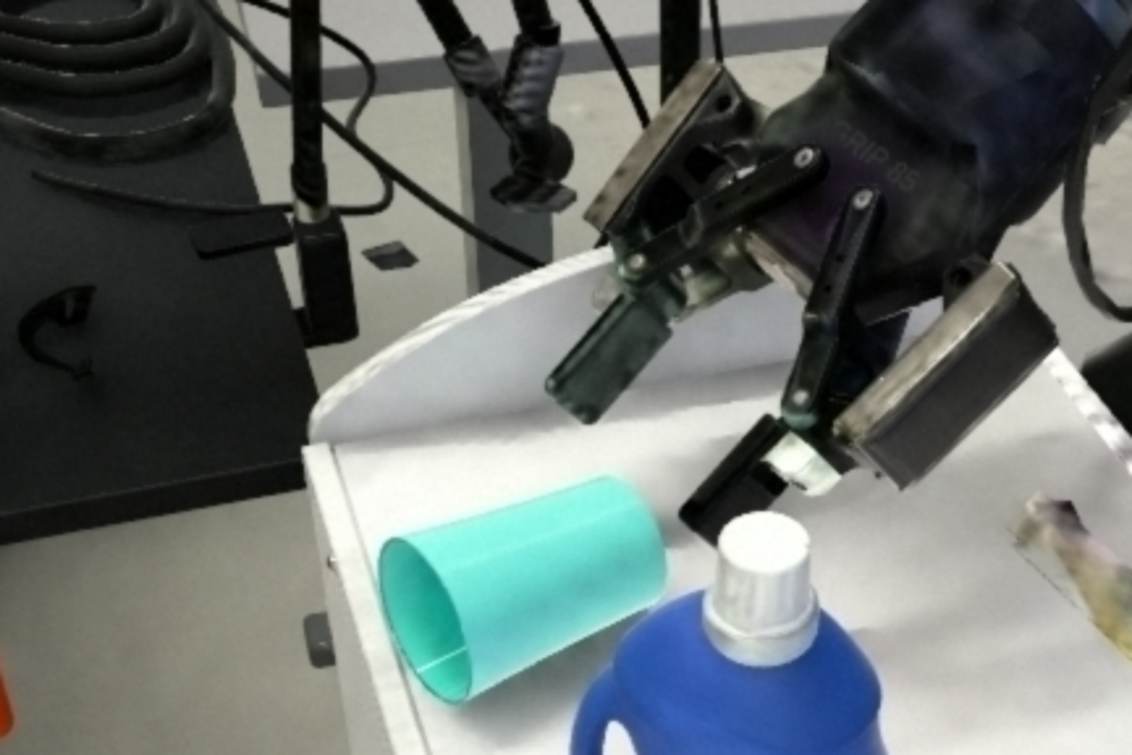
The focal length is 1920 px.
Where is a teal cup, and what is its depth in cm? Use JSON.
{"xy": [538, 575], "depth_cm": 51.1}
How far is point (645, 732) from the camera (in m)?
0.41
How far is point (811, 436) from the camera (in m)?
0.50
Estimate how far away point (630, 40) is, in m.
1.24
